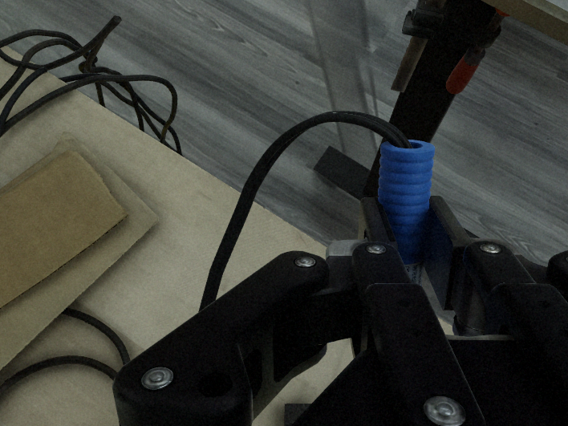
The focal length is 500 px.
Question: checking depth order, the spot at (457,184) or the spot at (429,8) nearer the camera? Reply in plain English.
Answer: Between the spot at (457,184) and the spot at (429,8), the lens is nearest to the spot at (429,8).

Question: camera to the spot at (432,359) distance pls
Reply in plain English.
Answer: From the lens, the spot at (432,359) is about 81 mm away.

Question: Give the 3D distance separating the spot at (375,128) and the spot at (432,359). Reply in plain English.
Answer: Going straight from the spot at (375,128) to the spot at (432,359) covers 89 mm.

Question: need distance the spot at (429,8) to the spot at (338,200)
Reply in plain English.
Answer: Going straight from the spot at (429,8) to the spot at (338,200) covers 867 mm.

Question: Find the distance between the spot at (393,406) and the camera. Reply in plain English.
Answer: Judging by eye, the spot at (393,406) is 77 mm from the camera.

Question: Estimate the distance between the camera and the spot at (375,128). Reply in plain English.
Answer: The camera is separated from the spot at (375,128) by 154 mm.

